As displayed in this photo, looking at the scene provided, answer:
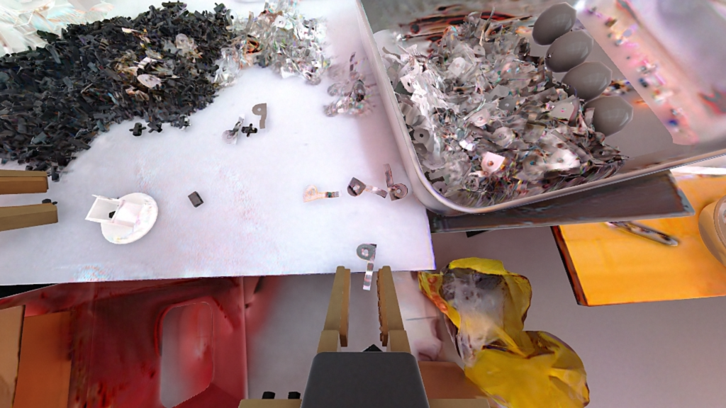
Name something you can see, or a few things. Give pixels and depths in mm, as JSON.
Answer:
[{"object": "white housing", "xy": [134, 227], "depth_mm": 131}, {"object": "yellow plastic bag", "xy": [506, 351], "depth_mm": 633}]

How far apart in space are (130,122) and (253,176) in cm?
10.9

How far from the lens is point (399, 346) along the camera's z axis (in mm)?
84

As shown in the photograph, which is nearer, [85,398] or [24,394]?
[24,394]

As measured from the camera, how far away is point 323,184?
146mm

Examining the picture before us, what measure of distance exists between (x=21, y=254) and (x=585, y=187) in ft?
1.022

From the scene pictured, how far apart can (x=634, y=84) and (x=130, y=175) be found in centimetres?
39.5

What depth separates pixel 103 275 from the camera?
0.128m

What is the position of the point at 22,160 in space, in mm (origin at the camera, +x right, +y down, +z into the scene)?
(-239, -31, 152)

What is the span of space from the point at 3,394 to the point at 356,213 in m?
0.532

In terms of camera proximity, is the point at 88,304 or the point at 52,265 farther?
the point at 88,304

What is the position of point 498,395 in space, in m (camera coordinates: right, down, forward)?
(0.360, 0.511, 0.578)

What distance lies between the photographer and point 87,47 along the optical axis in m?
0.170

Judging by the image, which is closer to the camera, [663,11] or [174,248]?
[174,248]

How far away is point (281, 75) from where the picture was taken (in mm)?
175

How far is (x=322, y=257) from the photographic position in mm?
130

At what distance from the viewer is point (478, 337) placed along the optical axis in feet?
2.092

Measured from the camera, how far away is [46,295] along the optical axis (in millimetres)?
445
